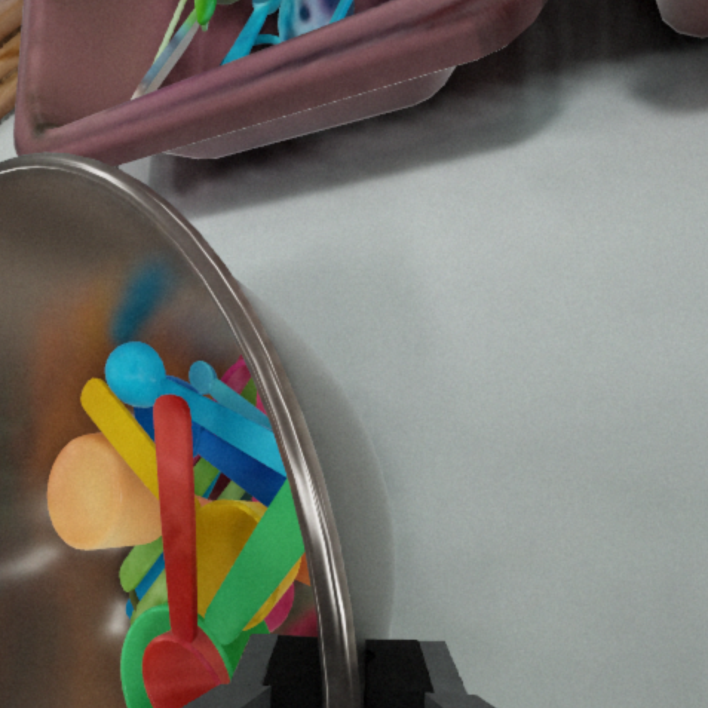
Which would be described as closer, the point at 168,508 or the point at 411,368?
the point at 168,508

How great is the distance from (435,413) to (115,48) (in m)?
0.248

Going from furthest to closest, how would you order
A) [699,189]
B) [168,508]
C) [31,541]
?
[31,541] → [699,189] → [168,508]

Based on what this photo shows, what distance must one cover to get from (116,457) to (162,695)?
0.096 m

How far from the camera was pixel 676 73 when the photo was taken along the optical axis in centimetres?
17.1

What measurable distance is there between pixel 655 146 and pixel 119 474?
24.6 cm

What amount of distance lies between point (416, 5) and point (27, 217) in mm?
129

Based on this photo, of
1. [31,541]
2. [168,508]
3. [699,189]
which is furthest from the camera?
[31,541]

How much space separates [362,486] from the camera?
96 millimetres

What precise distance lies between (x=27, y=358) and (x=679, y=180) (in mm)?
272

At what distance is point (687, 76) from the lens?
0.555ft

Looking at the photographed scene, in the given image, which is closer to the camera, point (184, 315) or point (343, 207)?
point (184, 315)

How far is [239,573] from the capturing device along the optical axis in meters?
0.138

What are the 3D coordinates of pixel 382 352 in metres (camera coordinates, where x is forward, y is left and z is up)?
(0.200, -0.012, -0.001)

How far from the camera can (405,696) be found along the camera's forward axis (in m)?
0.059

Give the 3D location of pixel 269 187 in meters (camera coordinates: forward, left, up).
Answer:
(0.239, 0.047, 0.089)

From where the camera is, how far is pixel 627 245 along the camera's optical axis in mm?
168

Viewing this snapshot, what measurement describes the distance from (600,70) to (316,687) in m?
0.225

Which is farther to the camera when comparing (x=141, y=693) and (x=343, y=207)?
(x=343, y=207)

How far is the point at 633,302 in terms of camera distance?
0.540 ft

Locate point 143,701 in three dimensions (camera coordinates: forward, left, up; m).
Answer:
(0.156, 0.084, -0.139)

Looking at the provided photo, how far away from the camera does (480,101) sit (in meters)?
0.199

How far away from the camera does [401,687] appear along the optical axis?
0.059 m
